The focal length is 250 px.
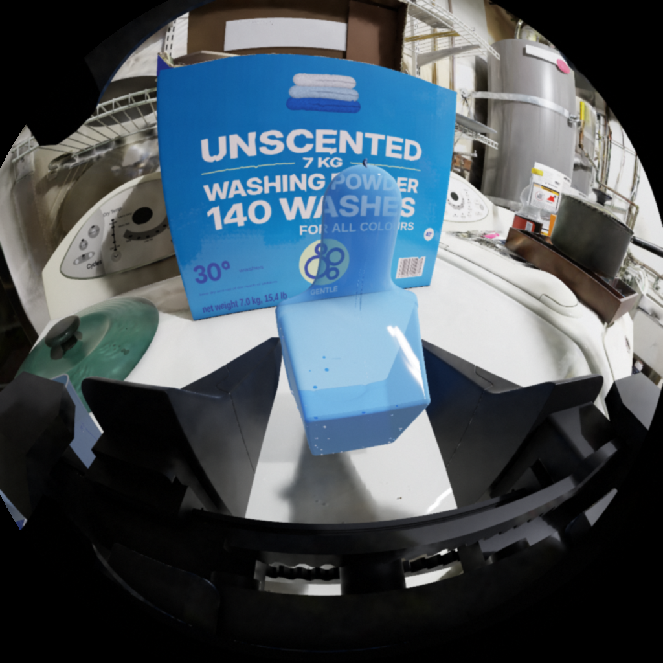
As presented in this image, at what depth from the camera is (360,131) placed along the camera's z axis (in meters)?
0.17

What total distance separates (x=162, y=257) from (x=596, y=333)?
0.67 meters

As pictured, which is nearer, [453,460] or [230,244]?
[453,460]

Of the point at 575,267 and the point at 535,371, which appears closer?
the point at 535,371

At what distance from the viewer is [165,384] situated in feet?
0.56

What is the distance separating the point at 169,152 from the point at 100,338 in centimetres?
20.2

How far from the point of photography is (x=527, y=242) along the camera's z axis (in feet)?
1.29

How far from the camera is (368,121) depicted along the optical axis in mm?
166

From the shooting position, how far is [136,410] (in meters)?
0.04

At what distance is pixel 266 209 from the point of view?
196mm

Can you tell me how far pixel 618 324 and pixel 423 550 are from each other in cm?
63.9

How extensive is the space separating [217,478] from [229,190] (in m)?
0.21

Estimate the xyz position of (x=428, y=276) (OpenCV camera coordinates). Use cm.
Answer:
(12.2, -7.0, 30.0)

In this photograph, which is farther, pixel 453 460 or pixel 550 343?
pixel 550 343

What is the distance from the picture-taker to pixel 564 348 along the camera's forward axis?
21.0cm

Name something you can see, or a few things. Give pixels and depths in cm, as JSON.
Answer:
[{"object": "gray saucepan", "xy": [575, 224], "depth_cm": 29.5}, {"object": "clear bottle", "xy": [532, 219], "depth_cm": 51.7}, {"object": "blue measuring cup", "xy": [327, 360], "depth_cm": 8.5}]

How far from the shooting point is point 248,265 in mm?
224

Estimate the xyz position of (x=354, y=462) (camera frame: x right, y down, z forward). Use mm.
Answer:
(13, 74, 130)
